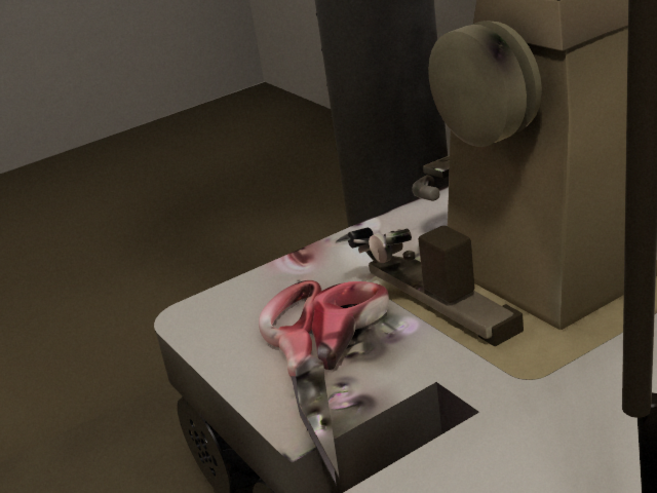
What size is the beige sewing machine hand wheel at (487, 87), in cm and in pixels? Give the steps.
Physical size ≈ 7.2 cm
Edge pixels: (463, 26), (507, 137)
Size in the image = √((507 − 463)² + (137 − 26)²) = 119 px
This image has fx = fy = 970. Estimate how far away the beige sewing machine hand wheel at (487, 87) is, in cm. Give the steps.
Depth = focal length × physical size / size in the image = 970 × 7.2 / 119 = 58.7 cm
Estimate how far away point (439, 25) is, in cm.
250.3
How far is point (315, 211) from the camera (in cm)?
252.7
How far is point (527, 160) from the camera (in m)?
0.627
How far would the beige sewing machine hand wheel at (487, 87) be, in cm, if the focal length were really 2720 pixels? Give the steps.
Depth = focal length × physical size / size in the image = 2720 × 7.2 / 119 = 164.6 cm
